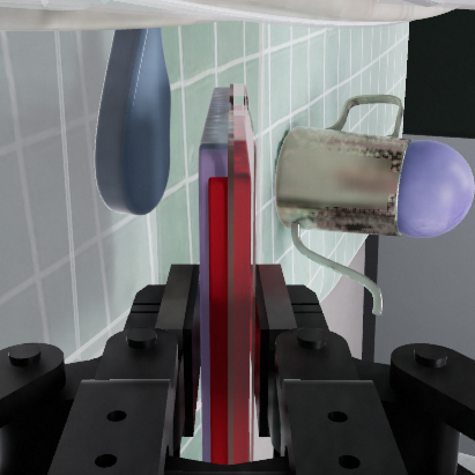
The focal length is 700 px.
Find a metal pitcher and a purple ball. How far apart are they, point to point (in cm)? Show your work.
Metal pitcher: at (319, 167), depth ≈ 44.4 cm
Purple ball: at (442, 171), depth ≈ 42.0 cm
Difference across the image ≈ 7.0 cm
Depth difference = 44.4 - 42.0 = 2.4 cm
Distance = sqrt(difference across the image^2 + depth difference^2) = sqrt(7.0^2 + 2.4^2) = 7.4 cm
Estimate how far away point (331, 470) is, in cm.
7.6
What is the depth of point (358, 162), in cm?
43.7
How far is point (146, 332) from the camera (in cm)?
11.7
